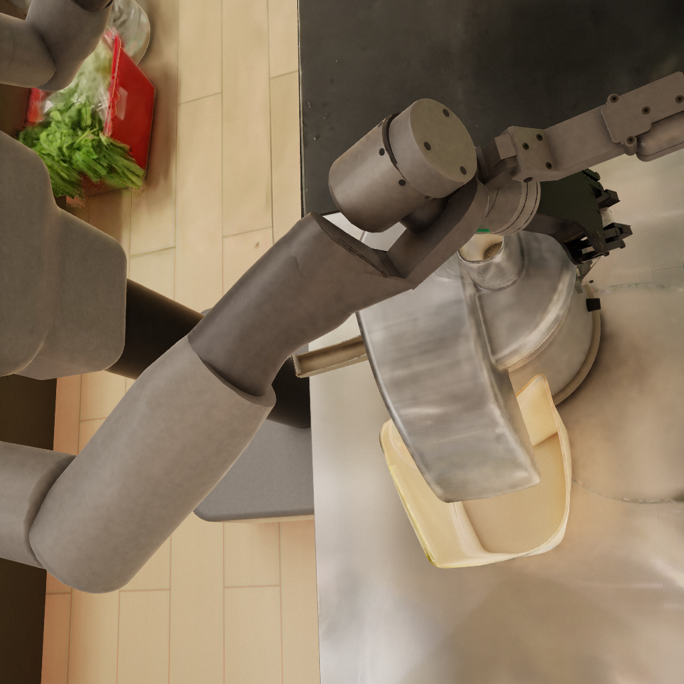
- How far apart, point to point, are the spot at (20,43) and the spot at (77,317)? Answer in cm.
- 36 centimeters
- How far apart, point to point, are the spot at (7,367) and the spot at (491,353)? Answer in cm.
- 48 centimeters
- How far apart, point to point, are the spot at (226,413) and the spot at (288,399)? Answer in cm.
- 95 centimeters
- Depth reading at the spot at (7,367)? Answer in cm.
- 79 centimeters
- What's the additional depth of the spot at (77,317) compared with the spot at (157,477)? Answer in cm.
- 39 centimeters
